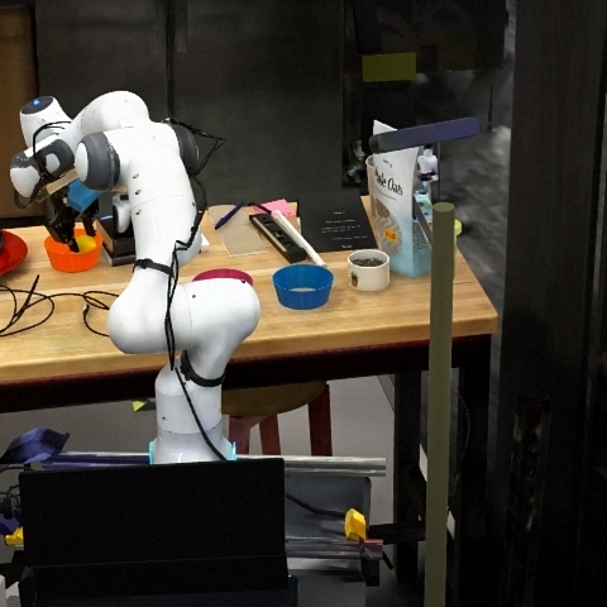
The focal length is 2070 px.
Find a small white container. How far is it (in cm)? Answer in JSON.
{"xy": [378, 278], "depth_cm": 402.3}
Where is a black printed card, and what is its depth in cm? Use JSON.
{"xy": [337, 220], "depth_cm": 425.9}
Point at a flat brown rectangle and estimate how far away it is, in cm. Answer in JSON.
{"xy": [240, 244], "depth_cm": 424.7}
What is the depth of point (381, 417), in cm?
553.2
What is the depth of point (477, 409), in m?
4.028
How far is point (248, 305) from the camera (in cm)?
341.4
